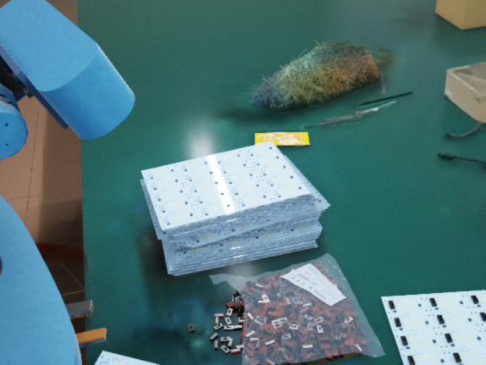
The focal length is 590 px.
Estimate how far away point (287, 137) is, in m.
1.23
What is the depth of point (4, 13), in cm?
41.8
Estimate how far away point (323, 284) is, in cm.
85.4
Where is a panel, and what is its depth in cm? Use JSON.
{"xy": [182, 182], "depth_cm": 96.7}
